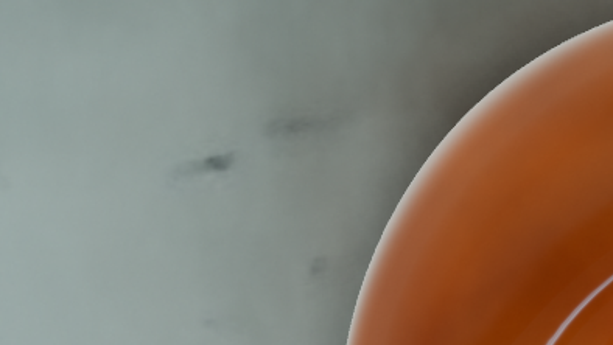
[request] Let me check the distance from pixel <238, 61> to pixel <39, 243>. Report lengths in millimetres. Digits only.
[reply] 33
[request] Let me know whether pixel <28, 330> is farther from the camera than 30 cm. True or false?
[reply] false
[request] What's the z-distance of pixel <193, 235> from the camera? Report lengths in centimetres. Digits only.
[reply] 17
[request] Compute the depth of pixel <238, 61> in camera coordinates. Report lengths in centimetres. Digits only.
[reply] 16
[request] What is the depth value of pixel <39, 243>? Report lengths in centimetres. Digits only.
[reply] 17
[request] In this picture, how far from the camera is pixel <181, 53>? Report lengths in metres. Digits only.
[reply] 0.16
